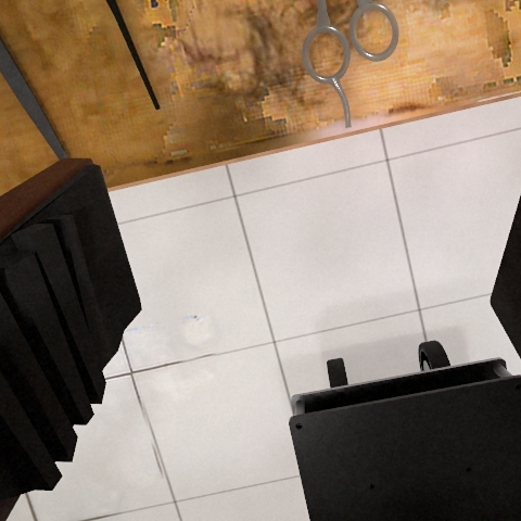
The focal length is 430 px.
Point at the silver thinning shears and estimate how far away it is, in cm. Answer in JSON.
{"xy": [321, 21], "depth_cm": 19.5}
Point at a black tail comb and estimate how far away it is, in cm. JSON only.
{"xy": [140, 67], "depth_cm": 20.0}
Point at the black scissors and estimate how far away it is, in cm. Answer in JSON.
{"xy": [37, 114], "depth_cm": 20.4}
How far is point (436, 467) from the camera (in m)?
0.851
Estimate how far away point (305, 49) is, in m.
0.197
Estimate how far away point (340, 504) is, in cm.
86.5
